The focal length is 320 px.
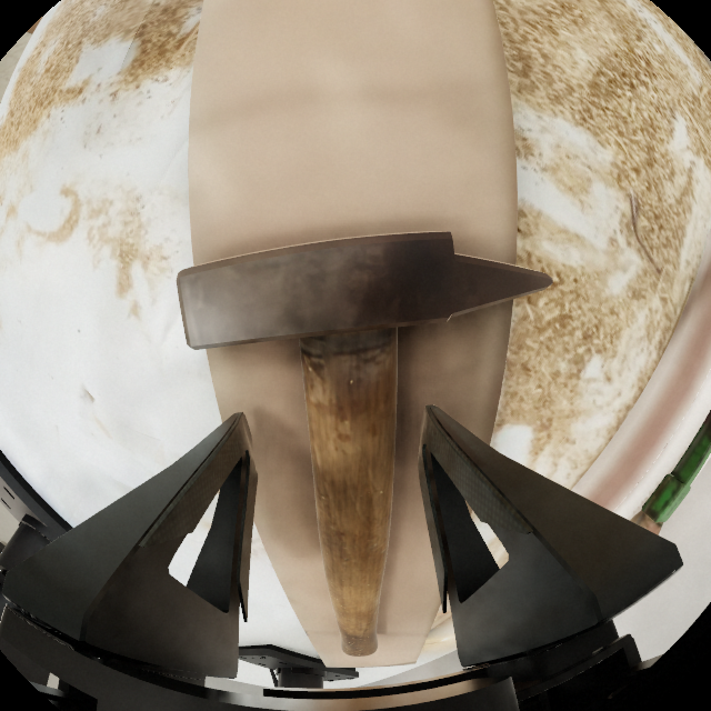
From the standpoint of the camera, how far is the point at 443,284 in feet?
0.245

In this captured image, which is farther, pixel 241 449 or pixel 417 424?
pixel 417 424

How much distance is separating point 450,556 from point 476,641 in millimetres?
26

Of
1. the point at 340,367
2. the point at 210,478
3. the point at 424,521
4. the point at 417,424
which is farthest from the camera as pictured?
the point at 424,521

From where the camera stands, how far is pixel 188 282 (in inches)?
2.78

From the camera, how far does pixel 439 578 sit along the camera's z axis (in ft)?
0.239

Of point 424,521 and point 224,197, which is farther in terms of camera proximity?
point 424,521

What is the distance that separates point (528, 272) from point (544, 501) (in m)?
0.058

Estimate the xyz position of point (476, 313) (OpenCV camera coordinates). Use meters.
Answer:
(0.039, -0.013, 0.098)

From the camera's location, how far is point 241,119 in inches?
2.77

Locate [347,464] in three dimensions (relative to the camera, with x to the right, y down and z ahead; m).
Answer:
(-0.003, 0.034, 0.095)

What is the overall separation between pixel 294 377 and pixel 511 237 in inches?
3.30

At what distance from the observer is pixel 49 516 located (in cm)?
15.3

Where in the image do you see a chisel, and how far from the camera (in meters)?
(668, 500), 0.113 meters

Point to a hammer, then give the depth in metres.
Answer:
[298, 296], 0.074 metres

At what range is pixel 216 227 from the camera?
83 millimetres

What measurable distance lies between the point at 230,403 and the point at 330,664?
0.393m

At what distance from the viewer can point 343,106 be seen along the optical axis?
0.071 meters

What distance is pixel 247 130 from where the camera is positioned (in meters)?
0.072
